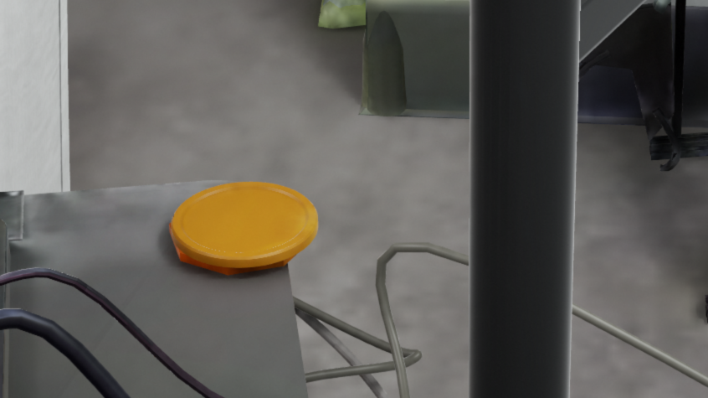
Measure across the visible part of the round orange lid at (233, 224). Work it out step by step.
True size ~ 6.9 cm
Edge pixels: (170, 224), (317, 224)
Apparent size = 317 - 170 = 147 px
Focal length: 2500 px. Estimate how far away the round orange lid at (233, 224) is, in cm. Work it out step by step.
Distance = focal length * true size / apparent size = 2500 * 6.9 / 147 = 117.3 cm
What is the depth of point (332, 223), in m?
2.758
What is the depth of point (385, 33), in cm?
291.5
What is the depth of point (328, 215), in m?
2.771
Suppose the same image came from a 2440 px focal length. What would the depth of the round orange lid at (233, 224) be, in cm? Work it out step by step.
Distance = focal length * true size / apparent size = 2440 * 6.9 / 147 = 114.5 cm
